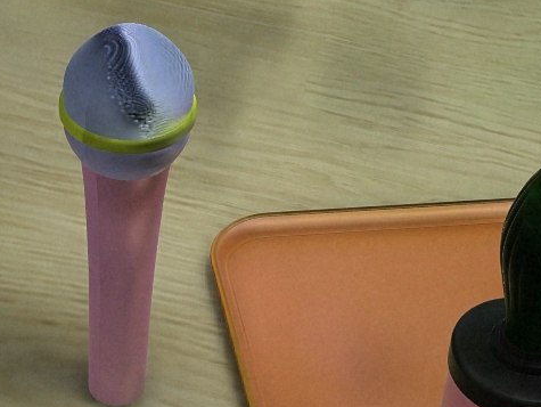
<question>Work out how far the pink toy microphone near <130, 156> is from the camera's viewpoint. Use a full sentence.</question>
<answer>The distance from the camera to the pink toy microphone near <130, 156> comes out to 73.7cm.</answer>
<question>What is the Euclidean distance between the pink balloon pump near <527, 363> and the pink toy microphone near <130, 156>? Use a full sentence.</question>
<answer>The distance of the pink balloon pump near <527, 363> from the pink toy microphone near <130, 156> is about 18.0cm.</answer>
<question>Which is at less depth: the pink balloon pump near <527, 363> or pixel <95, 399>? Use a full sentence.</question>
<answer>Of the pink balloon pump near <527, 363> and pixel <95, 399>, the camera is closer to the pink balloon pump near <527, 363>.</answer>
